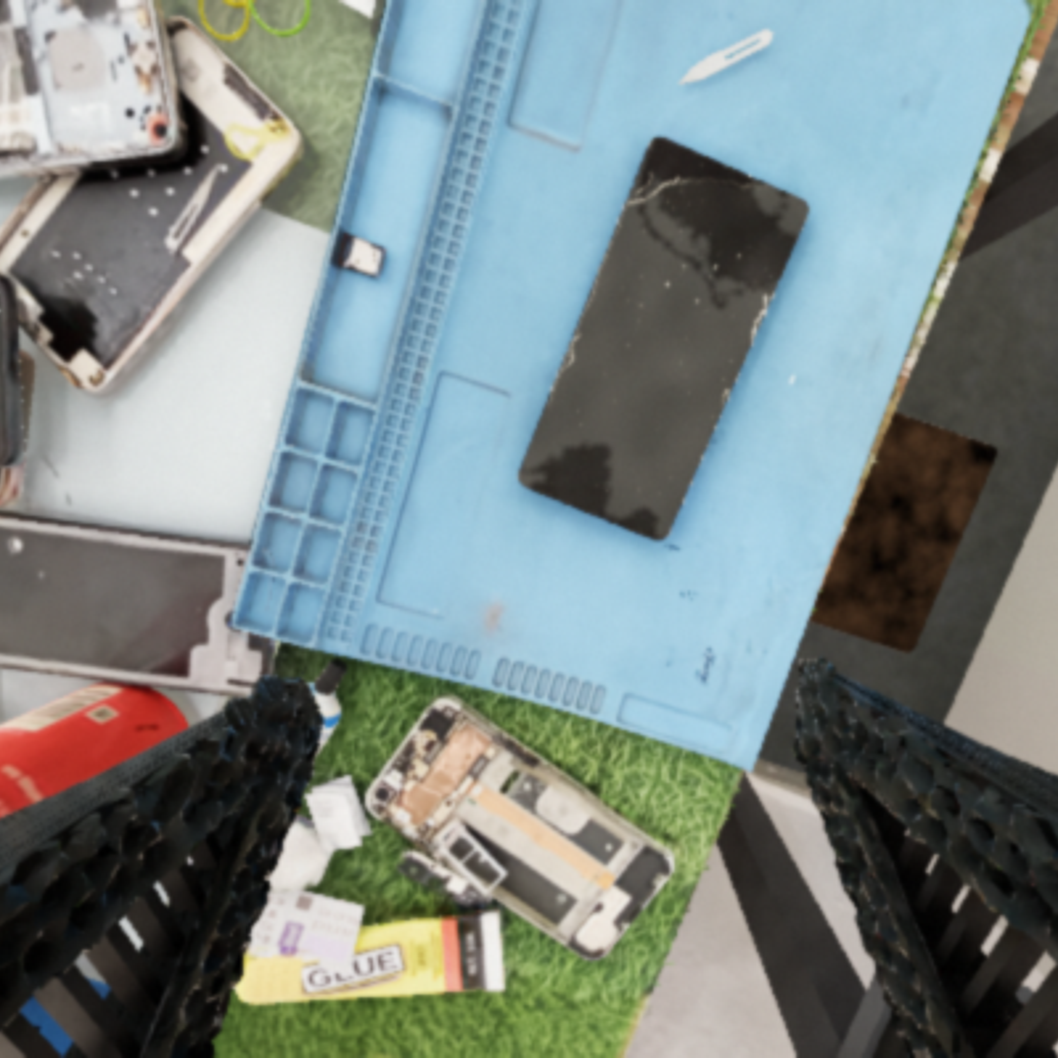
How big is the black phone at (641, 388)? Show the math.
Actual span ~ 15.8 cm
Edges: (589, 515), (732, 169)
Span in the image = sqrt((732 - 589)**2 + (515 - 169)**2) = 374 px
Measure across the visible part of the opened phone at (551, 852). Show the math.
Actual span ~ 15.0 cm
Edges: (399, 745), (639, 913)
Span in the image = sqrt((639 - 399)**2 + (913 - 745)**2) = 293 px
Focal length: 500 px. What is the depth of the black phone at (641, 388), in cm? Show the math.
Distance from the camera = focal length * actual span / span in the image = 500 * 15.8 / 374 = 21.1 cm
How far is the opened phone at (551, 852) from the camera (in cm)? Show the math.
Distance from the camera = focal length * actual span / span in the image = 500 * 15.0 / 293 = 25.6 cm
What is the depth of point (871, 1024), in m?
0.25
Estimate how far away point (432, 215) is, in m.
0.21
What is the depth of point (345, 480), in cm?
22.6
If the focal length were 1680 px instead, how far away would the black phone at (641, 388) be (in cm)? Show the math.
Distance from the camera = focal length * actual span / span in the image = 1680 * 15.8 / 374 = 71.0 cm
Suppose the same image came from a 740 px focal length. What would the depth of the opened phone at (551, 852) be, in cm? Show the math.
Distance from the camera = focal length * actual span / span in the image = 740 * 15.0 / 293 = 37.9 cm
